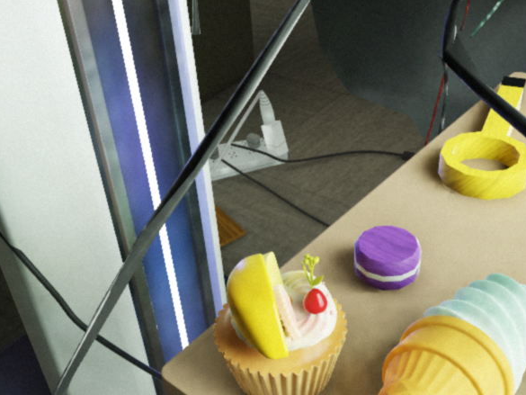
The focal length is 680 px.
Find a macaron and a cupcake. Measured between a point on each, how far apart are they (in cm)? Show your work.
Macaron: at (399, 258), depth ≈ 39.3 cm
Cupcake: at (276, 344), depth ≈ 30.5 cm
Gap across the image ≈ 8.1 cm
Depth gap = 39.3 − 30.5 = 8.8 cm
Straight-line distance = √(gap across the image² + depth gap²) = √(8.1² + 8.8²) = 12.0 cm
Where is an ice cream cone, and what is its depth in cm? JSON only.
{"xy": [436, 380], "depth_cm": 28.8}
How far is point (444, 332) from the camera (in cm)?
30.6
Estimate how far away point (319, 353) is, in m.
0.323
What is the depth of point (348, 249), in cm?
43.7
